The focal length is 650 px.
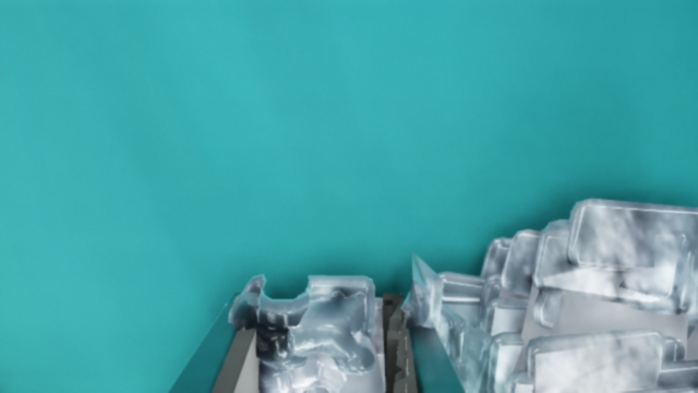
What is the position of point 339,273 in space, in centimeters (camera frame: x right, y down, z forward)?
(-0.2, 1.6, 13.2)

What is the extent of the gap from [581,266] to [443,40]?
0.159 feet

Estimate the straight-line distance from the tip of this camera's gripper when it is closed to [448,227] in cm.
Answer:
3.3

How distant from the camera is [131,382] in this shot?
0.448ft

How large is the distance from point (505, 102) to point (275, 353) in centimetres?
6.4

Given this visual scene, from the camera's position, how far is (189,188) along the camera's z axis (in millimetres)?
128

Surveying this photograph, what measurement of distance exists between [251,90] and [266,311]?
4.3 centimetres

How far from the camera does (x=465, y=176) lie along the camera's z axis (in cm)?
12.7

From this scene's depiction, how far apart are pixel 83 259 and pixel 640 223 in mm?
106

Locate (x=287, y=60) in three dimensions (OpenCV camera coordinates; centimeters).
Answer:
(-1.2, -2.6, 12.3)

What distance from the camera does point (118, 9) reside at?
0.122 metres

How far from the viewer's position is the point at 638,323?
109mm

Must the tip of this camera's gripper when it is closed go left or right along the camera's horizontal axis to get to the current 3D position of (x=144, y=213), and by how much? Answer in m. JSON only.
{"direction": "left", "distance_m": 0.036}

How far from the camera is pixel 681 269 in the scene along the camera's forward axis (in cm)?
10.8

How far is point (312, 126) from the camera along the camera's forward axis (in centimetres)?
12.6

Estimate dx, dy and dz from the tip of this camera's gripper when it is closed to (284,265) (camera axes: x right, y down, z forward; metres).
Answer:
(-0.009, -0.015, 0.002)

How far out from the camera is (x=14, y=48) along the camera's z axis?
123 mm

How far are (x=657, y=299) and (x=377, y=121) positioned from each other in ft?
0.192

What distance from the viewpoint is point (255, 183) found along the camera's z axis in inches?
5.04

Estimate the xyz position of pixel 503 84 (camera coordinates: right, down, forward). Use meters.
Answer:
(0.030, -0.021, 0.124)

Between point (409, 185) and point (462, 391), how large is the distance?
0.049 metres
